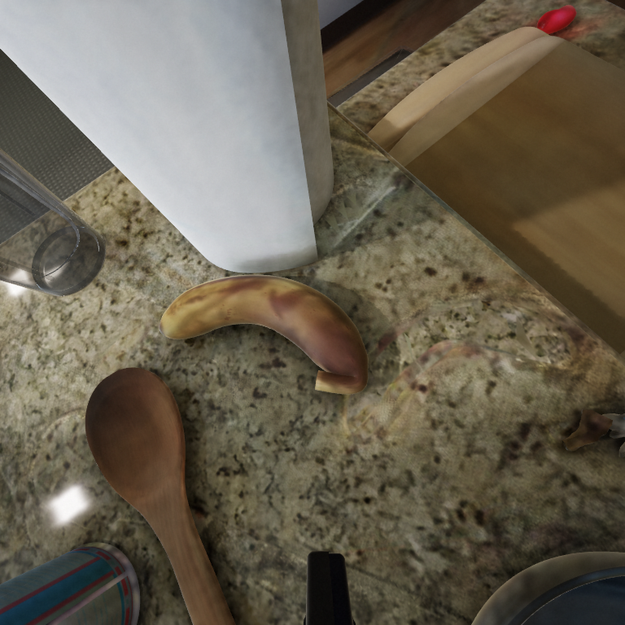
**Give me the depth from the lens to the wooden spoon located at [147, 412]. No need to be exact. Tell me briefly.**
About 0.24 metres.

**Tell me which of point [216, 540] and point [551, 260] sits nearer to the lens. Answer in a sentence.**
Point [216, 540] sits closer.

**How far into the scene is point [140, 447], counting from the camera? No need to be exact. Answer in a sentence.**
The depth is 0.23 metres.

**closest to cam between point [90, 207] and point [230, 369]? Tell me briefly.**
Point [230, 369], it seems.

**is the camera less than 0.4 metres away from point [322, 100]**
yes

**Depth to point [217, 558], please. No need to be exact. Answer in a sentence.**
The depth is 0.22 metres.

